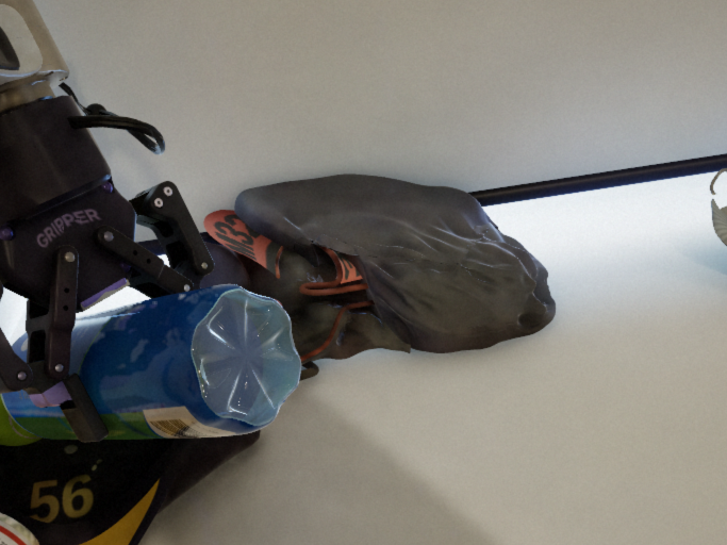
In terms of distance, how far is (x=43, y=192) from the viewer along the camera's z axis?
37.9 cm

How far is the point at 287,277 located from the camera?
24.48 inches

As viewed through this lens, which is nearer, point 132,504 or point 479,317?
point 132,504

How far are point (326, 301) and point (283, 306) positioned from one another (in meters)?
0.035

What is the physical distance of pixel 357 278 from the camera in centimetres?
61.0

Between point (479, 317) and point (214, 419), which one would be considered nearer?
point (214, 419)

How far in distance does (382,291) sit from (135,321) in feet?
0.753

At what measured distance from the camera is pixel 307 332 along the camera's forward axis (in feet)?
1.976

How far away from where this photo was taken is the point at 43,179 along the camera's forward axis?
0.379 meters

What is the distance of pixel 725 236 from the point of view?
618 millimetres

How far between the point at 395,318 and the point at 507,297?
85 millimetres

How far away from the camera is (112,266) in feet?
1.389

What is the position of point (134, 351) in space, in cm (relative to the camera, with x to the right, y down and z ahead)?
(-10.8, 3.8, 36.9)

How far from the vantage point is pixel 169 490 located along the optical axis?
478 millimetres

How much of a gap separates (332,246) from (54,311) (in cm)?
26.2

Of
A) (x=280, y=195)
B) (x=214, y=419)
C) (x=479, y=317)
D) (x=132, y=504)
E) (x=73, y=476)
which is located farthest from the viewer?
(x=280, y=195)

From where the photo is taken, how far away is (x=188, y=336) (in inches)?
13.67

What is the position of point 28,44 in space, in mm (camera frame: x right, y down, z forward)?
(-158, -108, 370)

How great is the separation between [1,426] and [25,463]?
4.1cm

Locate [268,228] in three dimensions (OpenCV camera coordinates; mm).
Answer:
(-78, -37, 647)

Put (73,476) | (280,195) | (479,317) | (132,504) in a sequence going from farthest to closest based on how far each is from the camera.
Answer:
(280,195) > (479,317) > (73,476) > (132,504)

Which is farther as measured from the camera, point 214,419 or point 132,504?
point 132,504

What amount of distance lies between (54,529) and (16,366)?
0.156m
